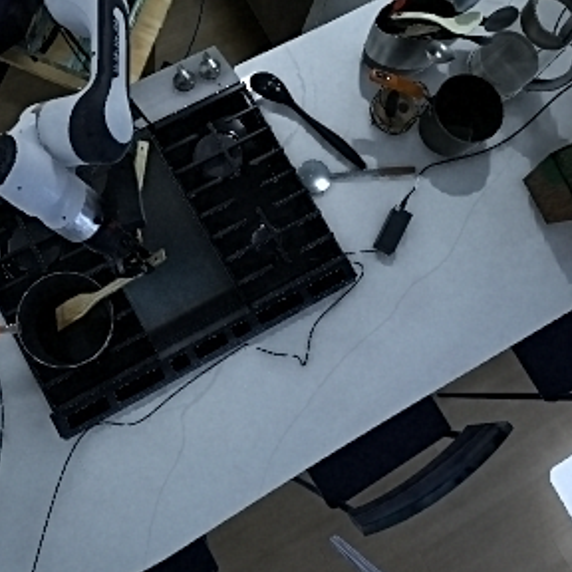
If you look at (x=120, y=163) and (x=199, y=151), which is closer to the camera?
(x=120, y=163)

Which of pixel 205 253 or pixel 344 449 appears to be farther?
pixel 344 449

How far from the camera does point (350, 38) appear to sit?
4.812 feet

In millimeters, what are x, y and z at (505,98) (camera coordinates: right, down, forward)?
(546, -474, 1517)

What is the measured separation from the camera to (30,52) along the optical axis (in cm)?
143.3

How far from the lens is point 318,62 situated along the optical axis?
143.5 cm

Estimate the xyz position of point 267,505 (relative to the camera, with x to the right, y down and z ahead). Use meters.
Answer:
(-0.077, 0.856, 2.088)

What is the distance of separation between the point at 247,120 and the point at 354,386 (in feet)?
2.29

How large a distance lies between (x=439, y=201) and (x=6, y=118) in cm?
172.4

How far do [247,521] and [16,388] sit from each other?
4.069ft

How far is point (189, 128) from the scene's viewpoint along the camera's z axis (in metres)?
1.34

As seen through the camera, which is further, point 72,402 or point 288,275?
point 288,275

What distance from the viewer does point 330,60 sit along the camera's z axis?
1443 mm

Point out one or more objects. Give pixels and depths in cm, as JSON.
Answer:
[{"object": "black chair", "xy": [374, 515], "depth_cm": 126.5}, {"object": "wooden spatula", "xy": [78, 310], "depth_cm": 105.2}, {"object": "large pot", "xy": [76, 344], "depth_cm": 113.7}]

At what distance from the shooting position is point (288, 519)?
6.884 ft

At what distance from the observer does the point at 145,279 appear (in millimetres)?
1210

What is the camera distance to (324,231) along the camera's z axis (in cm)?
134.6

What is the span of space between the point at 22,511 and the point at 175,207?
0.76 metres
